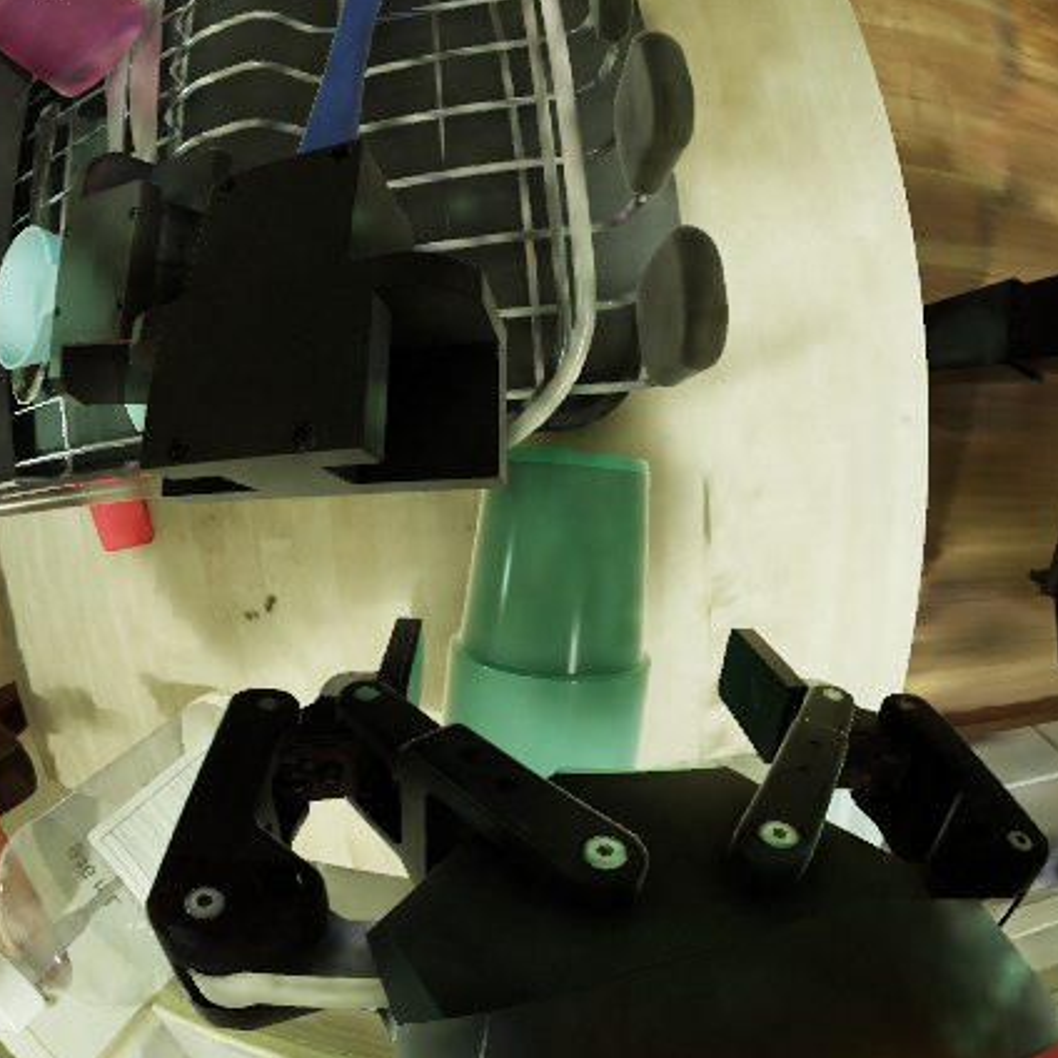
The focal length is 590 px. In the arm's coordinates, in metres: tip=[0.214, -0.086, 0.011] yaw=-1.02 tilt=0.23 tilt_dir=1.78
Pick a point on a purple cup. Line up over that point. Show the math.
Purple cup: pixel (78, 21)
Spot straight below the gripper: (579, 597)
Gap right in the image ≈ -0.250 m
Gap up in the image ≈ 0.273 m
Image right, in the arm's axes = (cos(yaw), sin(yaw)) = (cos(-1.02), sin(-1.02)) = (0.523, -0.852)
Image up, in the arm's axes = (-sin(yaw), cos(yaw)) = (0.852, 0.523)
Move = gap right * image right + gap up * image up = -0.250 * (0.523, -0.852) + 0.273 * (0.852, 0.523) = (0.102, 0.356) m
New position = tip + move = (0.214, -0.086) + (0.102, 0.356) = (0.316, 0.270) m
Length of the move = sqrt(0.102^2 + 0.356^2) = 0.370 m
Already lined up (within 0.02 m)? 0.370 >= 0.02, so no
